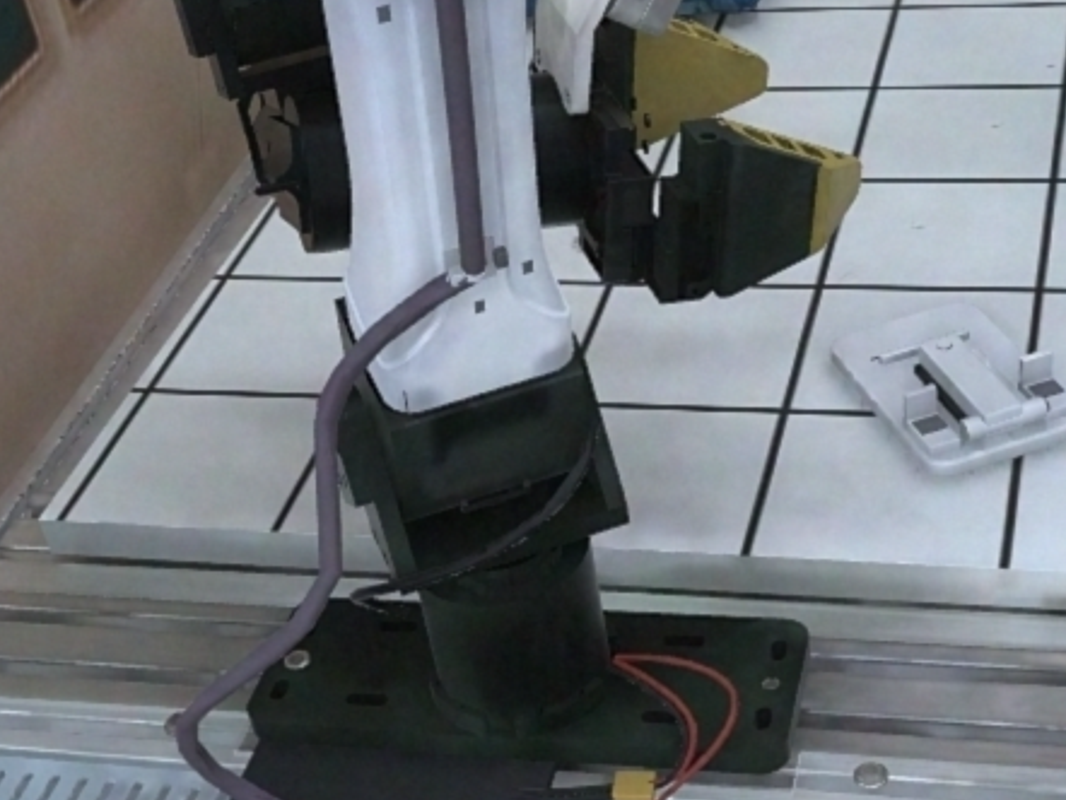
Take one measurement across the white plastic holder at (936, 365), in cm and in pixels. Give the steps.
Physical span ≈ 7.4 cm
Edges: (875, 412), (1051, 357)
Apparent span = √((1051 - 875)² + (412 - 357)²) = 184 px
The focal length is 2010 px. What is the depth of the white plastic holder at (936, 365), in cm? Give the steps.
Depth = focal length × physical span / apparent span = 2010 × 7.4 / 184 = 80.8 cm
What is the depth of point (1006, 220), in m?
0.955
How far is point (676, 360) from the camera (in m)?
0.900
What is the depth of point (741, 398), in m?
0.870
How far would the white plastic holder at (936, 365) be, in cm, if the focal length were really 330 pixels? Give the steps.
Depth = focal length × physical span / apparent span = 330 × 7.4 / 184 = 13.3 cm
